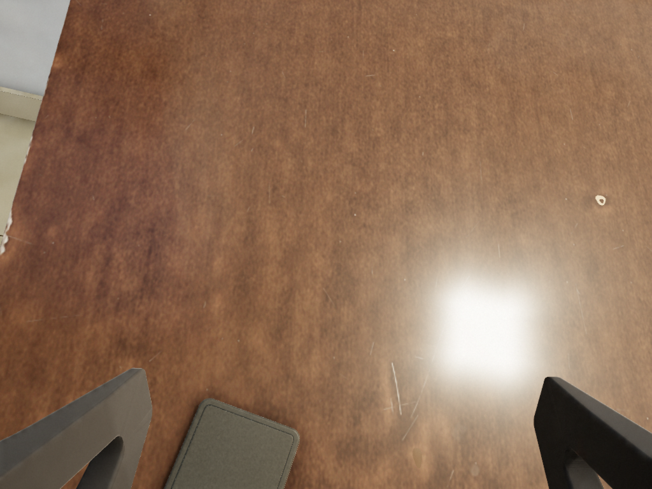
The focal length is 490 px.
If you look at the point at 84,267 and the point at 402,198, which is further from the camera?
the point at 402,198

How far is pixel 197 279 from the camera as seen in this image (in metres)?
0.326

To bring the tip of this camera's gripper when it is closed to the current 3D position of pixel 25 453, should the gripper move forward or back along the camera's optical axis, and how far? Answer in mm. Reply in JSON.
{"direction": "back", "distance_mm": 39}

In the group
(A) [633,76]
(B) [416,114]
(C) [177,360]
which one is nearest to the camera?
(C) [177,360]

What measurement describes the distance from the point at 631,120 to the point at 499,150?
0.471 ft

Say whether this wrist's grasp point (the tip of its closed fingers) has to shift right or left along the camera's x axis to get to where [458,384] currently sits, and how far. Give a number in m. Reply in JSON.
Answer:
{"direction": "right", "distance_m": 0.087}

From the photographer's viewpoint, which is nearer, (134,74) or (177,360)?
(177,360)

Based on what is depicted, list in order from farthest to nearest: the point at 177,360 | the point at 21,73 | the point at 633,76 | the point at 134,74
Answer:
the point at 21,73, the point at 633,76, the point at 134,74, the point at 177,360

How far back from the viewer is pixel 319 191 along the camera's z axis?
36.4cm

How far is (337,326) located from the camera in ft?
1.088

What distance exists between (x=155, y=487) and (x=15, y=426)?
3.43 inches

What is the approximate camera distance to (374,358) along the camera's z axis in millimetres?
329

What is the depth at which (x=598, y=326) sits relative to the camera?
36.6 cm

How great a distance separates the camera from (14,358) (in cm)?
29.1

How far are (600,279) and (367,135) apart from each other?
21.3 centimetres

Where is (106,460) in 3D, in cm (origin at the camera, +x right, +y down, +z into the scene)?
(-4.5, 4.4, 10.0)

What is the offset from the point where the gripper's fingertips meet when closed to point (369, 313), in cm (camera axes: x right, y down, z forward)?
(2.7, 1.4, 22.7)

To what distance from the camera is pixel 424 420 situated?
32.0 cm

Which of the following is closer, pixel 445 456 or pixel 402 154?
pixel 445 456

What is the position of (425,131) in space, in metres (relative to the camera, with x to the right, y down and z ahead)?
(0.081, -0.093, 0.400)

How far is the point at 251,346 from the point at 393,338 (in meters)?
0.097

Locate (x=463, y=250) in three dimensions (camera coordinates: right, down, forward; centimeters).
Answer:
(10.3, 0.5, 36.8)

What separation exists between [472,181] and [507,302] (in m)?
0.100

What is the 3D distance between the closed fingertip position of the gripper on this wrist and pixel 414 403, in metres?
0.230

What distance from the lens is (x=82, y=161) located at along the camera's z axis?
0.340 meters

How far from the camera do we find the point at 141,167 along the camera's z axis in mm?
346

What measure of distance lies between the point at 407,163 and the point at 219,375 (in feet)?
0.695
